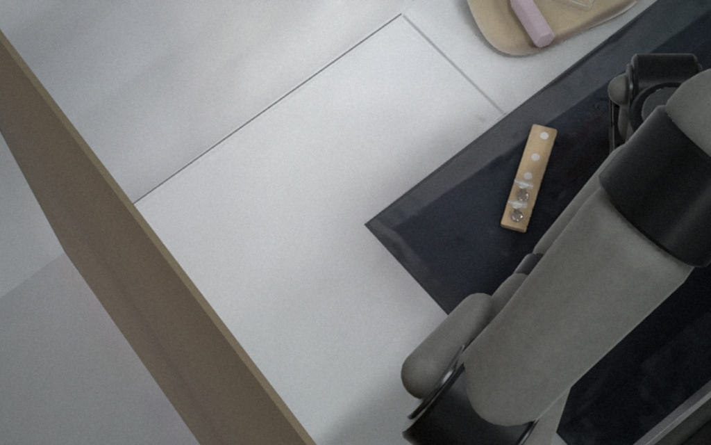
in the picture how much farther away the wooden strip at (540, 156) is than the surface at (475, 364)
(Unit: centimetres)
46.8 centimeters

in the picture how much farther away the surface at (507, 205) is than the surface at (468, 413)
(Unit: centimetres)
44.2 centimeters

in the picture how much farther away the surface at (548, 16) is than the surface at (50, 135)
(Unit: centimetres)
63.7 centimeters

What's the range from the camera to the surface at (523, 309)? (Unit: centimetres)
100.2 centimeters

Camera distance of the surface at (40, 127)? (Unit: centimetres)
96.9 centimeters

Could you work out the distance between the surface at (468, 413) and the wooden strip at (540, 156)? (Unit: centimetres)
51.1 centimeters

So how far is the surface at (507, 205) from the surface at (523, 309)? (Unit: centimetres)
48.2 centimeters

